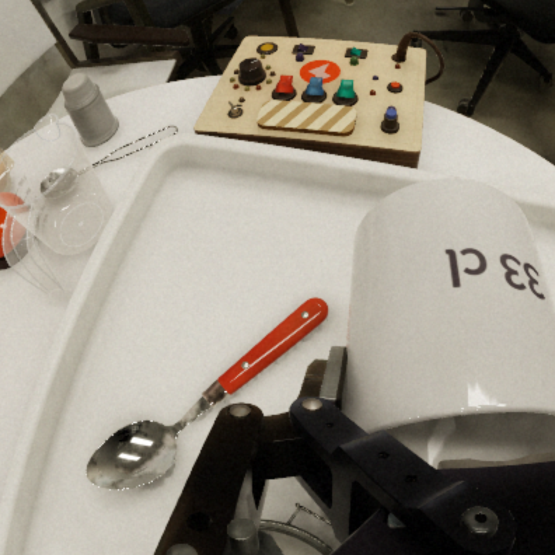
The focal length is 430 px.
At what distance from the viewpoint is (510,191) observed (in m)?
0.279

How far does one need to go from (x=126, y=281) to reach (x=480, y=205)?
267 millimetres

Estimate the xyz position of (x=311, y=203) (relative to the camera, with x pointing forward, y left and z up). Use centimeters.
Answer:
(33.1, -2.6, 5.7)

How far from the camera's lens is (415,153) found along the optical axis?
1.020ft

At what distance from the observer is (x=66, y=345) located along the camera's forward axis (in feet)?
0.926

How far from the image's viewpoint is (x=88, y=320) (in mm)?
301

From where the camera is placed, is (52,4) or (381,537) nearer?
(381,537)

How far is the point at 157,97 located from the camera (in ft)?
1.403

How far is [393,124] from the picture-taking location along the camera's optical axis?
314 millimetres

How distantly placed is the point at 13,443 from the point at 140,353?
0.136m

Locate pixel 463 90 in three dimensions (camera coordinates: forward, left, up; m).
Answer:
(1.368, -0.668, 0.682)

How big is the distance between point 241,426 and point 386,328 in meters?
0.051

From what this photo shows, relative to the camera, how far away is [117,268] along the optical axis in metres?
0.323

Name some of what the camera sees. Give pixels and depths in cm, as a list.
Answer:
- grey container (97, 125): 38.7 cm
- red-handled spoon (149, 456): 26.0 cm

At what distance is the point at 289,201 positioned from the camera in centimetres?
33.5

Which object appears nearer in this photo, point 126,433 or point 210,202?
point 126,433

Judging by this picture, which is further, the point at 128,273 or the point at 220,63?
the point at 220,63

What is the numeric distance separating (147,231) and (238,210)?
0.078 metres
